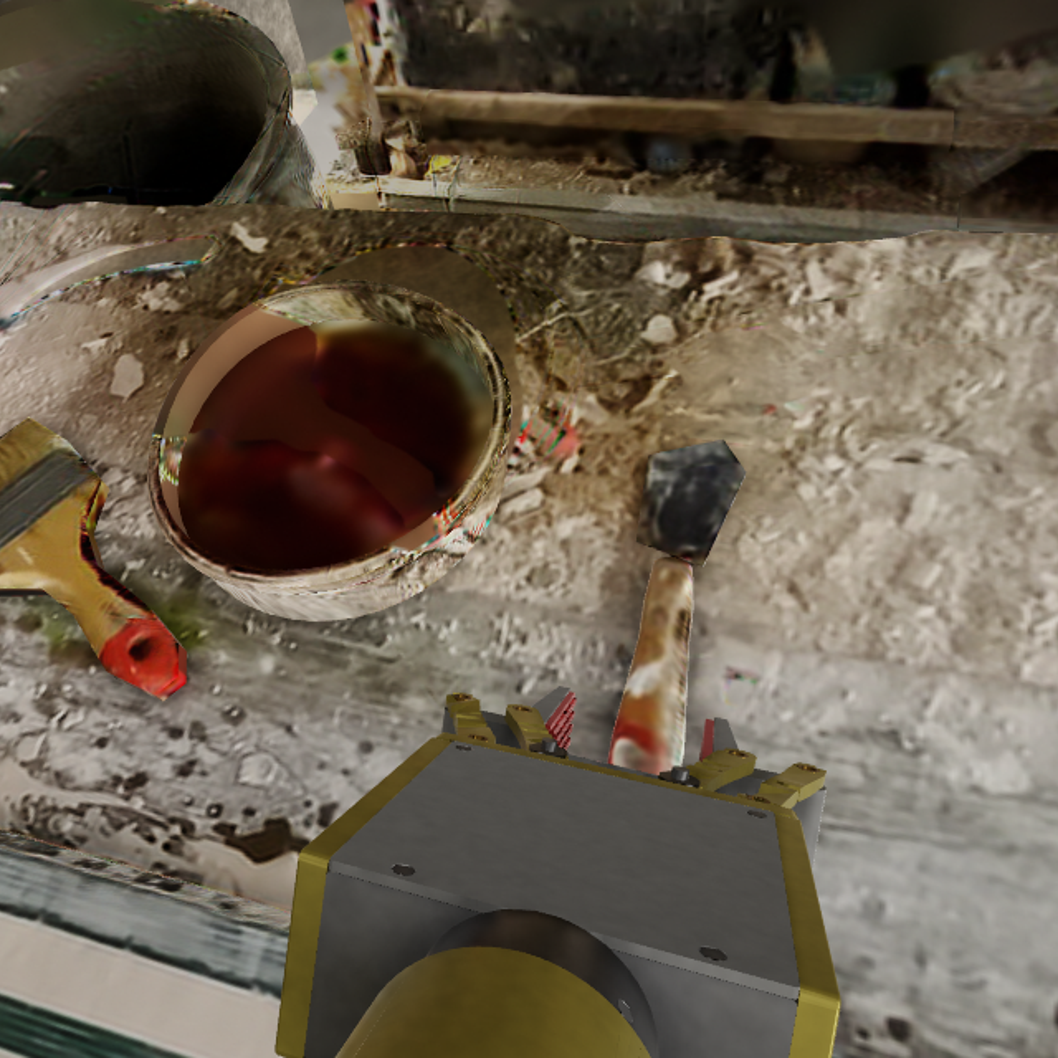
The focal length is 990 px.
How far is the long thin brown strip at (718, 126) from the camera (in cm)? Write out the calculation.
Physical span ~ 84.1 cm
Opposite edges: (420, 121), (953, 131)
Span in the image = sqrt((953 - 420)**2 + (131 - 121)**2) = 533 px
Distance = focal length * physical span / span in the image = 990 * 84.1 / 533 = 156.2 cm
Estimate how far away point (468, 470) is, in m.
0.491
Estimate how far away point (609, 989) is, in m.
0.151
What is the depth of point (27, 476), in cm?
55.9
